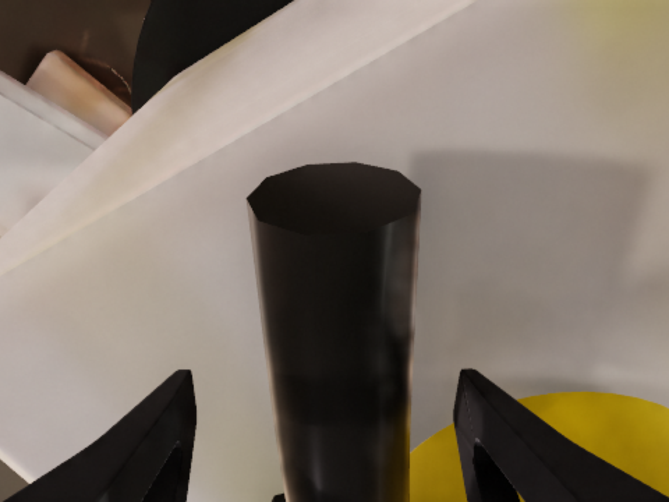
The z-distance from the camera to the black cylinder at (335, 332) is 9.4 cm.
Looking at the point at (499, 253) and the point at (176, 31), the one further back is the point at (176, 31).
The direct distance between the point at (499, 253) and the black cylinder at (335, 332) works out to 5.9 cm.
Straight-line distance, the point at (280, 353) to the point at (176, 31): 38.7 cm.
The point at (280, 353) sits 10.1 cm from the camera.
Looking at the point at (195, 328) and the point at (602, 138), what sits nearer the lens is the point at (602, 138).
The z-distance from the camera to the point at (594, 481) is 7.6 cm.
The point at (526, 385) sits 15.6 cm from the camera.
